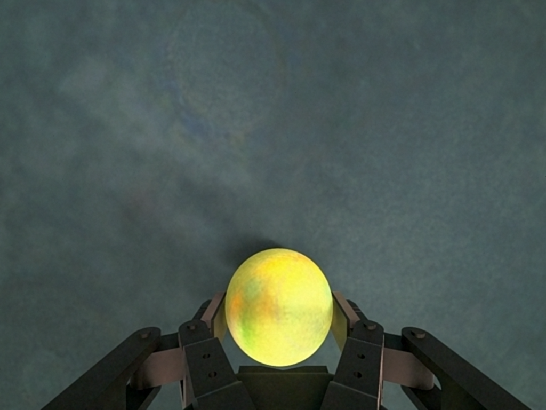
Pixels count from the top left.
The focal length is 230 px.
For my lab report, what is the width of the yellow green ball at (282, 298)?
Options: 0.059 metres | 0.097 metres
0.059 metres
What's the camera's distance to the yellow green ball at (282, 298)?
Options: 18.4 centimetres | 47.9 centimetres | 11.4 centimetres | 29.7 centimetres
11.4 centimetres
